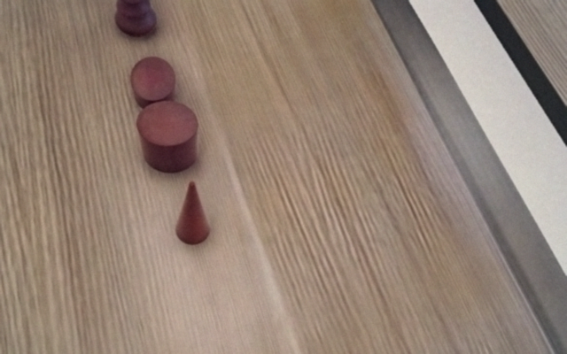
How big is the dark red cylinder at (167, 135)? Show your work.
Actual span ≈ 5.2 cm
Opposite edges: (167, 100), (167, 172)
Span in pixels = 172 − 100 = 72 px
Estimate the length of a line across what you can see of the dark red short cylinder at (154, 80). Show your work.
Actual span ≈ 3.4 cm
Opposite edges: (131, 86), (175, 75)
Span in pixels = √((175 − 131)² + (86 − 75)²) = 45 px
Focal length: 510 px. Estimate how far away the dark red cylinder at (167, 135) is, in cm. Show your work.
Distance = focal length × actual span ÷ span in pixels = 510 × 5.2 ÷ 72 = 36.8 cm
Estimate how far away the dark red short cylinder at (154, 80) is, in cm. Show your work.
Distance = focal length × actual span ÷ span in pixels = 510 × 3.4 ÷ 45 = 38.5 cm
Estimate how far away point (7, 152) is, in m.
0.359
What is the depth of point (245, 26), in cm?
44.3
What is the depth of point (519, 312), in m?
0.362
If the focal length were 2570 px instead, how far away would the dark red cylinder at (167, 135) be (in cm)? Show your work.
Distance = focal length × actual span ÷ span in pixels = 2570 × 5.2 ÷ 72 = 185.6 cm
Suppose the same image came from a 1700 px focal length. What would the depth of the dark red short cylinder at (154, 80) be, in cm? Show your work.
Distance = focal length × actual span ÷ span in pixels = 1700 × 3.4 ÷ 45 = 128.4 cm
